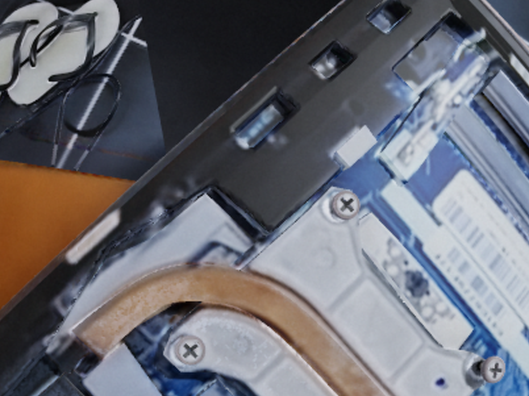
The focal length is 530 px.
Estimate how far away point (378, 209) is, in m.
0.117
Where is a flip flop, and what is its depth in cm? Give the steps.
Position in the image: (74, 40)
Opposite edges: (15, 81), (119, 14)
Span in the image = sqrt((119 - 15)^2 + (81 - 14)^2) = 124 px
Physical span: about 23.4 cm
Depth = focal length * physical span / span in the image = 530 * 23.4 / 124 = 100.0 cm
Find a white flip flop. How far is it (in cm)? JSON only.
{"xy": [1, 44], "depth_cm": 96.3}
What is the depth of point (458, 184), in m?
0.118
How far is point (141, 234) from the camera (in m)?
0.117
